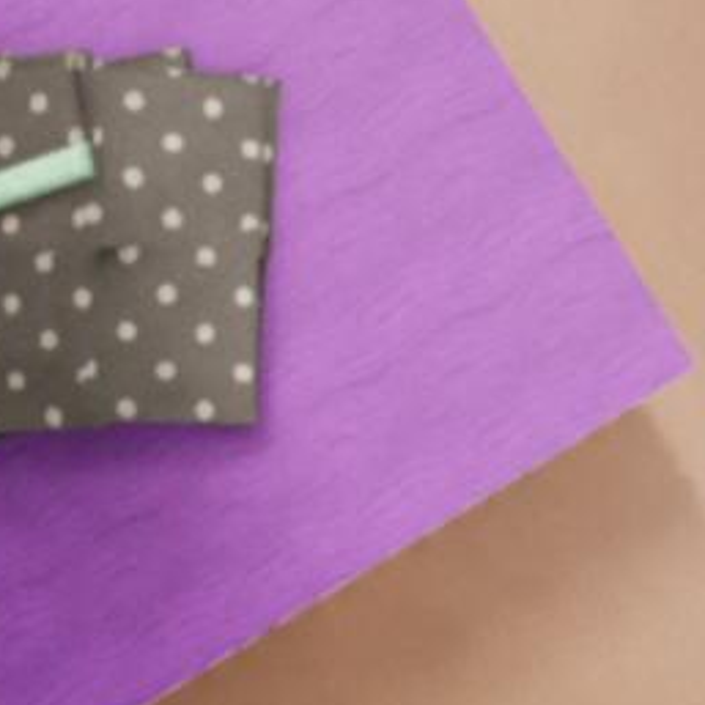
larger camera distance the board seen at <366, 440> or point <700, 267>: point <700, 267>
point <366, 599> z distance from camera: 57.7 cm
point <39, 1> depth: 55.9 cm
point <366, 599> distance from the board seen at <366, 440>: 13.3 cm
